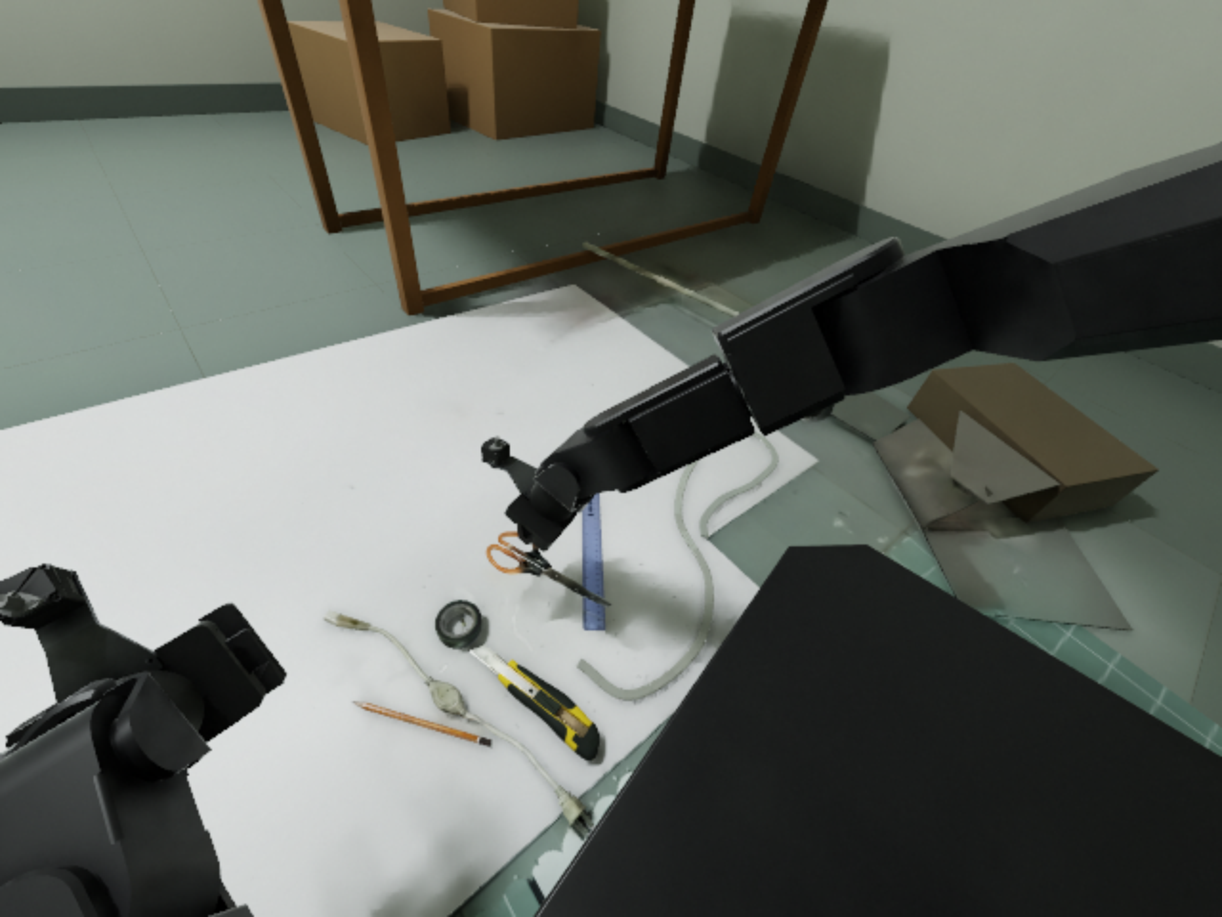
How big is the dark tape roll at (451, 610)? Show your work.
True span ≈ 6.2 cm
Edges: (459, 599), (459, 649)
Span in the image = 649 - 599 = 50 px
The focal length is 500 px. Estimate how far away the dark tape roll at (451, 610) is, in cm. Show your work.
Depth = focal length × true span / span in the image = 500 × 6.2 / 50 = 62.0 cm
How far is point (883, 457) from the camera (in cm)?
98.4
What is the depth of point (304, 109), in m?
1.207
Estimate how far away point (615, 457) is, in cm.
48.4
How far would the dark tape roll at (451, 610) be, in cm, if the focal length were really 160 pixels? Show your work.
Depth = focal length × true span / span in the image = 160 × 6.2 / 50 = 19.8 cm
